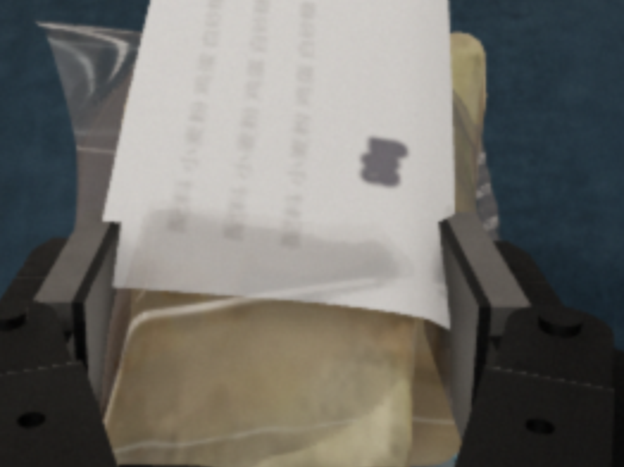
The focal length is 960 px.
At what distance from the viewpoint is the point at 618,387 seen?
0.114 metres

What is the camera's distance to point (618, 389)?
0.371ft

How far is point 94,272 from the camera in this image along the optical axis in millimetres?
129

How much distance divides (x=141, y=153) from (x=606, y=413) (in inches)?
3.47

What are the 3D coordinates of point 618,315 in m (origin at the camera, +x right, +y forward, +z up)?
(0.097, 0.316, -0.025)

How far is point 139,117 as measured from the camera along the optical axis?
6.21 inches

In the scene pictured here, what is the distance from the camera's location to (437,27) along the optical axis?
17.7cm

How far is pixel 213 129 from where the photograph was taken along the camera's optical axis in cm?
15.6

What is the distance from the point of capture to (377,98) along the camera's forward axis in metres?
0.160

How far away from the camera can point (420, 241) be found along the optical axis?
0.145m

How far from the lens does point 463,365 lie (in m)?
0.132

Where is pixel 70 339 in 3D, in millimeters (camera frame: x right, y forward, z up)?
(-30, 120, -13)

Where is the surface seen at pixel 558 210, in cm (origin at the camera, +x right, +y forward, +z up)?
(8.3, 33.3, 0.8)

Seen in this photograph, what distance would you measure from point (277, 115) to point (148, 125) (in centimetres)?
2.1
